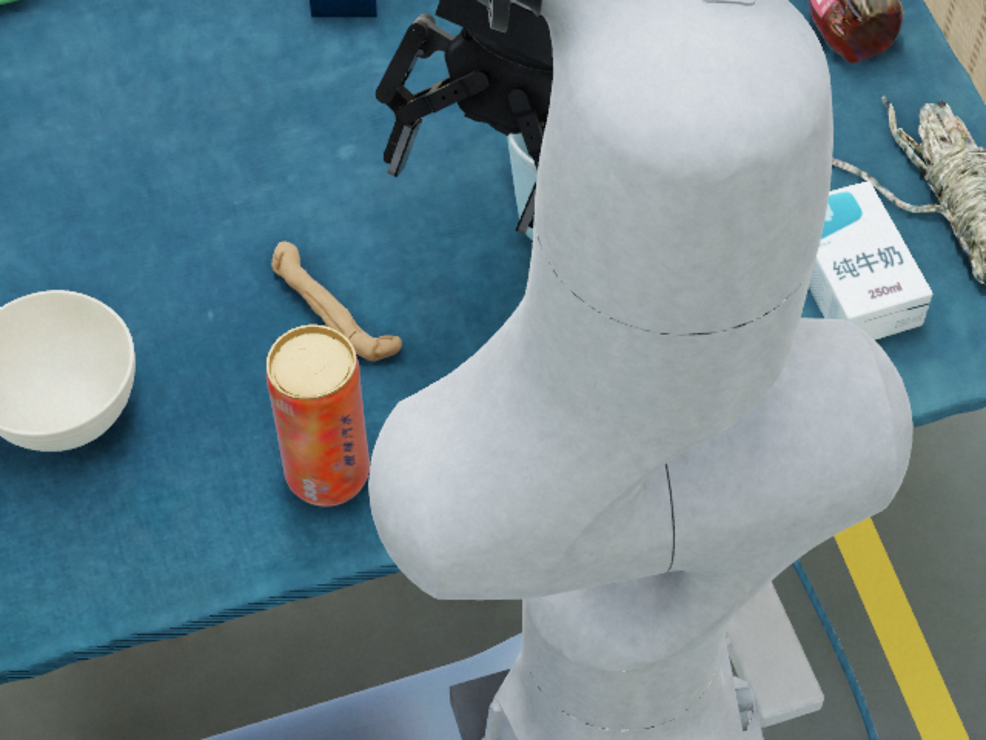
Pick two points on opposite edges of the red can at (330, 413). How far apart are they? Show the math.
Actual size ≈ 5.7 cm
Endpoints: (274, 420), (363, 410)
Size in pixels = √((363 - 274)² + (420 - 410)²) = 90 px
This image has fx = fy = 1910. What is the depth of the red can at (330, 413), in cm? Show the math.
Distance from the camera = focal length × actual size / size in pixels = 1910 × 5.7 / 90 = 121.0 cm
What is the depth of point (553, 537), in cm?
82.8
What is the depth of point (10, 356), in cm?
132.6
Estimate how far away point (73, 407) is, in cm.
132.5
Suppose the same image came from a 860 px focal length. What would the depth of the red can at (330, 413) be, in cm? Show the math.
Distance from the camera = focal length × actual size / size in pixels = 860 × 5.7 / 90 = 54.5 cm
